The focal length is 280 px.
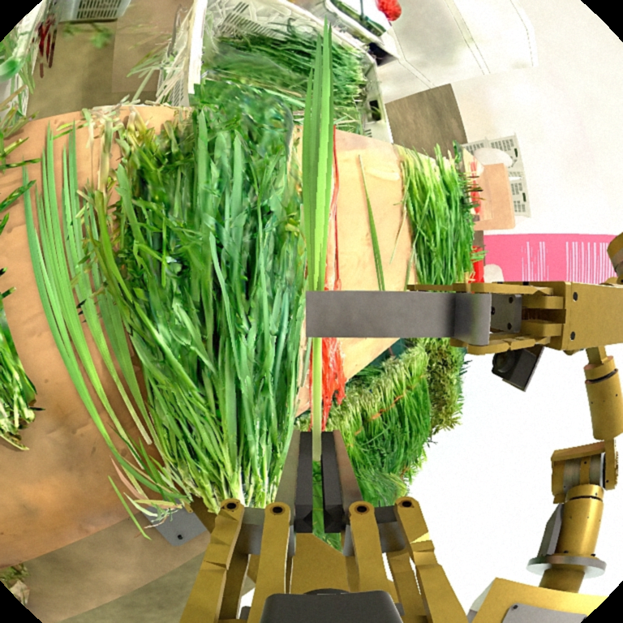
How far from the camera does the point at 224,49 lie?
485mm

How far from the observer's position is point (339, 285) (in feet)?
1.49

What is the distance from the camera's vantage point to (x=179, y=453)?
240 millimetres

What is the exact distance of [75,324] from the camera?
200 millimetres

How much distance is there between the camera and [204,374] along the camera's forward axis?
22.7 cm

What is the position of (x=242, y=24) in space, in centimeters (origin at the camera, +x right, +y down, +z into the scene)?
(-19.1, -80.1, 48.4)

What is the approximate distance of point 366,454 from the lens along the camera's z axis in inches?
41.21

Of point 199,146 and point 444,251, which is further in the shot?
point 444,251

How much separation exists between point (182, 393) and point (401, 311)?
0.19 m

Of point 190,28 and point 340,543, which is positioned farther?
point 340,543

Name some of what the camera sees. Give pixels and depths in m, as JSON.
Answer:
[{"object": "long green plant", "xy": [314, 218], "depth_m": 0.154}]

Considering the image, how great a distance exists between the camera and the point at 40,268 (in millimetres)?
171

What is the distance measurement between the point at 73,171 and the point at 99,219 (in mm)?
64

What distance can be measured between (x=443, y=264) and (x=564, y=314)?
25.32 inches

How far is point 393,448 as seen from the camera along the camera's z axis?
121.4 centimetres

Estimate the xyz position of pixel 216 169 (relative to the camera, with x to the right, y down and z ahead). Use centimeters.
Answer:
(-8.6, -12.7, 22.4)

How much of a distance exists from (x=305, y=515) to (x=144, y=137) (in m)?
0.34

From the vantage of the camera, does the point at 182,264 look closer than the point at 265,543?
No
